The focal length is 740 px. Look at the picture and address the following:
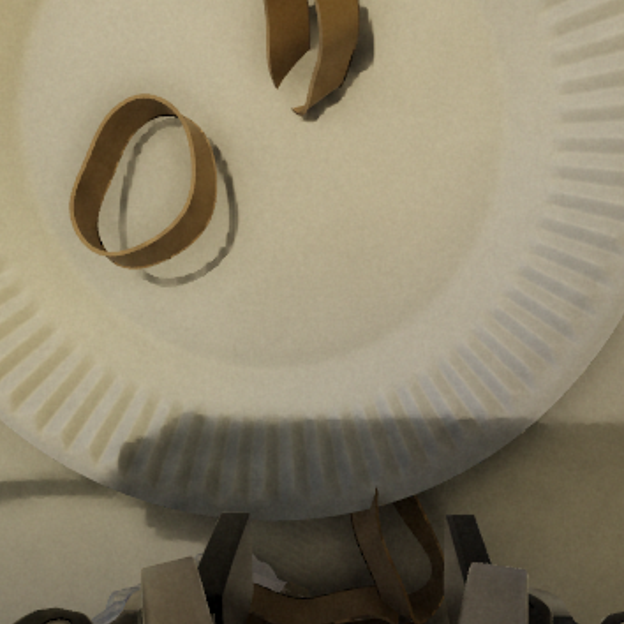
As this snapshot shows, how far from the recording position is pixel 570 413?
0.226 metres

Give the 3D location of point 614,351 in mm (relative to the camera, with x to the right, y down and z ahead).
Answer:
(93, 12, 221)

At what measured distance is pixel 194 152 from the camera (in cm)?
19.5

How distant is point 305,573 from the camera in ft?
0.800

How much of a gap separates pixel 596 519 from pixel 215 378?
0.427 feet

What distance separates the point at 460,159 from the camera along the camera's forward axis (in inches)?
8.36

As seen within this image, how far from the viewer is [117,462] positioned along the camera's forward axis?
221 mm

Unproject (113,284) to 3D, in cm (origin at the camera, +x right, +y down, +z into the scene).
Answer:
(-5.9, -0.8, 22.8)

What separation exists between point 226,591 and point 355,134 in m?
0.130

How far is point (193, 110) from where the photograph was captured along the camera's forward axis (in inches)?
8.49

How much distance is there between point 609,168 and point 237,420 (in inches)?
5.10

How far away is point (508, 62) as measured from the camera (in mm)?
205

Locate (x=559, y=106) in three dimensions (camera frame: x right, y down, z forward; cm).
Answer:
(6.9, -5.7, 20.3)

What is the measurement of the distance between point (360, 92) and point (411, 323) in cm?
6.8

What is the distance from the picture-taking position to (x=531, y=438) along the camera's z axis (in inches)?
9.00

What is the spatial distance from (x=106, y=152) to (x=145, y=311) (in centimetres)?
4.9

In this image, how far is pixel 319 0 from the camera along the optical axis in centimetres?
17.8
